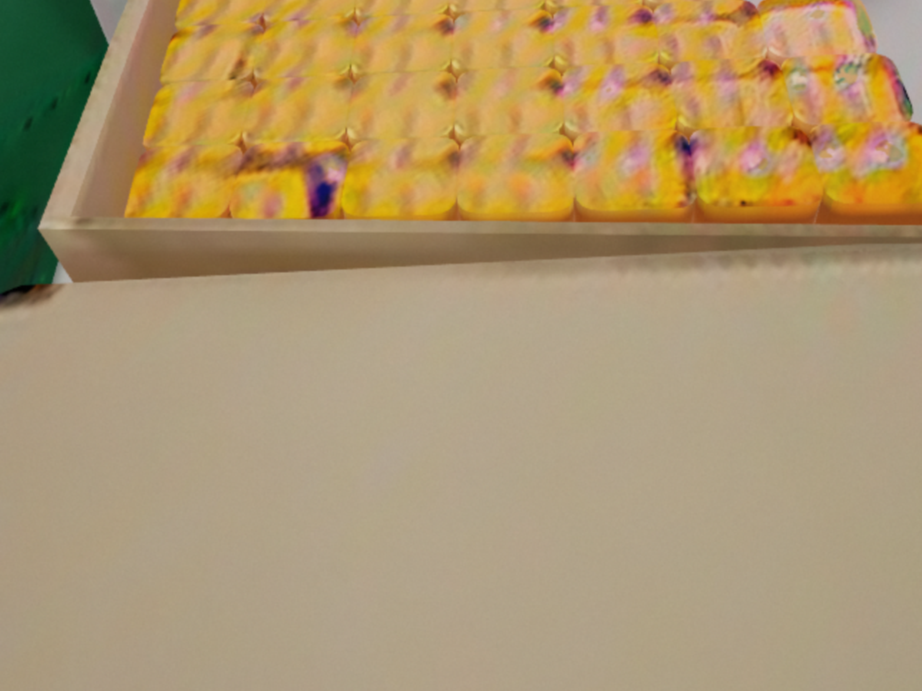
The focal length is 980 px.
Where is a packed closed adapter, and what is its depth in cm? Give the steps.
Position in the image: (417, 91)
Opposite edges: (349, 111), (454, 107)
Apparent span = √((454 - 349)² + (111 - 107)²) = 105 px
Actual span ≈ 3.1 cm
Depth = focal length · actual span / apparent span = 980 · 3.1 / 105 = 28.9 cm
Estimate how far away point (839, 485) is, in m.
0.18
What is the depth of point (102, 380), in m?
0.22
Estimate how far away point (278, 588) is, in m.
0.18
